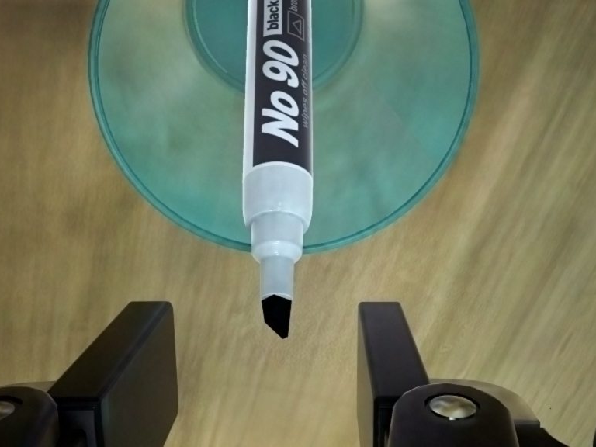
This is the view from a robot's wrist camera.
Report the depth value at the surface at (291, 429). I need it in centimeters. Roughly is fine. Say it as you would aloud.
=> twenty-nine centimetres
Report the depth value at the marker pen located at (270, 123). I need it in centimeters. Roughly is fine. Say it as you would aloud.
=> fourteen centimetres
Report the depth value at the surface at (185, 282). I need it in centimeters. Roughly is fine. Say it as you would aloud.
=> twenty-four centimetres
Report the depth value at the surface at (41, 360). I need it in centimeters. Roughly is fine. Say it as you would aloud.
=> twenty-six centimetres
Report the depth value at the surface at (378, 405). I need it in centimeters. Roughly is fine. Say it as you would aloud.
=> seven centimetres
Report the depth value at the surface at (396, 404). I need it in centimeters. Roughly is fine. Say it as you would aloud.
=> six centimetres
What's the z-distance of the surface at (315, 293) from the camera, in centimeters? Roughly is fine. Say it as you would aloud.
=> twenty-five centimetres
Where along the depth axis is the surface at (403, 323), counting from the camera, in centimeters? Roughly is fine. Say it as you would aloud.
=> nine centimetres
